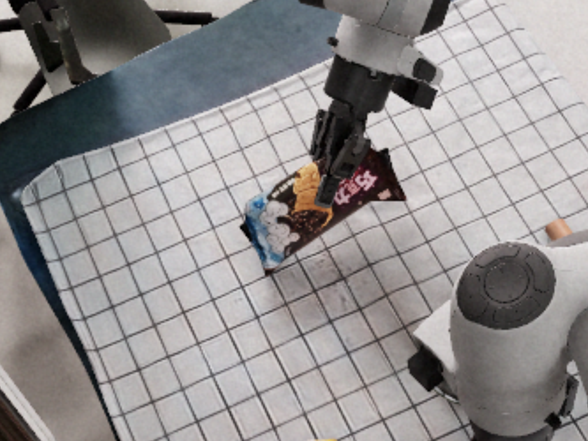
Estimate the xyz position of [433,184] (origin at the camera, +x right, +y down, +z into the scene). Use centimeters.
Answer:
(17.3, -4.5, 167.1)

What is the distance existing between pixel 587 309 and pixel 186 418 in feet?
2.241

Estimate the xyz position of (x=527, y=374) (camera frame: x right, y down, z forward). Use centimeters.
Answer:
(17.0, 11.3, 97.9)

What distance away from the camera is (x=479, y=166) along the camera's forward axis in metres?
1.674

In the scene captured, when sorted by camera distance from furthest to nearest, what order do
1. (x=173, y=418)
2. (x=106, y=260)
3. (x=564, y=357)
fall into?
(x=106, y=260)
(x=173, y=418)
(x=564, y=357)

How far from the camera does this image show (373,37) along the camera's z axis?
152.7cm

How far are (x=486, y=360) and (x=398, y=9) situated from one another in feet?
1.863

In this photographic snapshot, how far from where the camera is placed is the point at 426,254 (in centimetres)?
161.9

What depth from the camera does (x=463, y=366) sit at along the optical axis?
3.294 ft

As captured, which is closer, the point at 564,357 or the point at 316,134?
the point at 564,357

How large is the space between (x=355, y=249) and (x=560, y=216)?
0.249 metres

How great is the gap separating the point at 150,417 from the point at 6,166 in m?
0.436

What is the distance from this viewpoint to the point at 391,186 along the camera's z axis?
5.358ft

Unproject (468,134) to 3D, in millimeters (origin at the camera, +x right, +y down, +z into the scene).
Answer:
(220, -108, 1701)

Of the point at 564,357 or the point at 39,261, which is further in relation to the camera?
the point at 39,261

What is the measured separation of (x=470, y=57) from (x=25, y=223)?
0.616 metres

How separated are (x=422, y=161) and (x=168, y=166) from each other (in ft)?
1.074

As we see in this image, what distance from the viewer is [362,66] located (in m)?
1.546

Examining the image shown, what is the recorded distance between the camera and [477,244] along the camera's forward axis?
1616 mm

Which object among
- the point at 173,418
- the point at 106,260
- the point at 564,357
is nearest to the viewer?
the point at 564,357

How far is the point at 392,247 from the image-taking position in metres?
1.632

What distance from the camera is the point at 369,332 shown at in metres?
1.575

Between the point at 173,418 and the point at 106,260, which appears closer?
the point at 173,418
